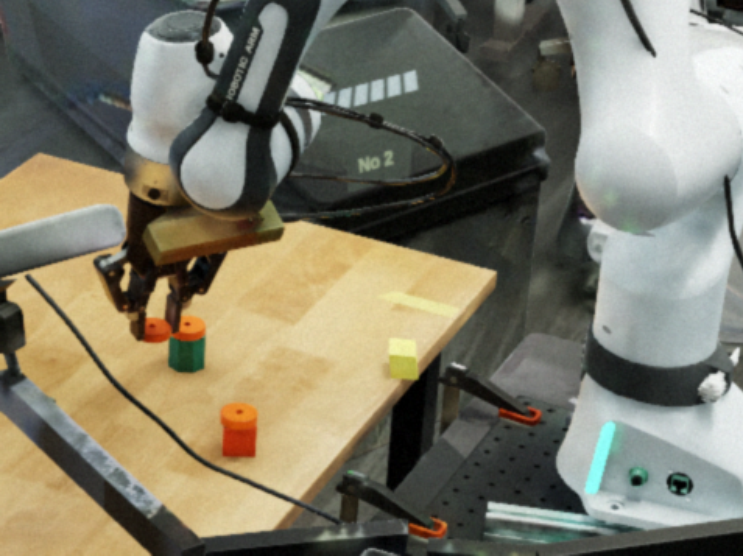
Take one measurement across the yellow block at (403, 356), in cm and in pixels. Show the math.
Real span: about 4.1 cm
Opposite edges: (403, 339), (403, 378)
Apparent span = 378 - 339 = 39 px
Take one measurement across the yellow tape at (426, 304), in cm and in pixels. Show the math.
Real span: about 8.7 cm
Opposite edges: (387, 295), (461, 314)
Apparent span = sqrt((461 - 387)^2 + (314 - 295)^2) = 76 px
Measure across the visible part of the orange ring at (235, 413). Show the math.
Real span: about 3.7 cm
Opposite edges: (220, 416), (258, 416)
Apparent span = 258 - 220 = 38 px
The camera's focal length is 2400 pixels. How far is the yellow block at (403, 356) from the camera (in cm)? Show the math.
Distance = focal length * real span / apparent span = 2400 * 4.1 / 39 = 252.3 cm
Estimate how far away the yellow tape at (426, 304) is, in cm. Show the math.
Distance = focal length * real span / apparent span = 2400 * 8.7 / 76 = 274.7 cm
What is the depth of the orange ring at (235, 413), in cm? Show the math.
Distance = focal length * real span / apparent span = 2400 * 3.7 / 38 = 233.7 cm
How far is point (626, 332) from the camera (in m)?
2.061
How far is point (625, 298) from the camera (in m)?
2.050
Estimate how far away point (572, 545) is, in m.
1.708
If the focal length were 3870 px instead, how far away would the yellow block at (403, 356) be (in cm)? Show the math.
Distance = focal length * real span / apparent span = 3870 * 4.1 / 39 = 406.8 cm
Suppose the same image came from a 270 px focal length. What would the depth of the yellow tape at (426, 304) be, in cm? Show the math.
Distance = focal length * real span / apparent span = 270 * 8.7 / 76 = 30.9 cm
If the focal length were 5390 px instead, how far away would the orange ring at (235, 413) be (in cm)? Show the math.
Distance = focal length * real span / apparent span = 5390 * 3.7 / 38 = 524.8 cm
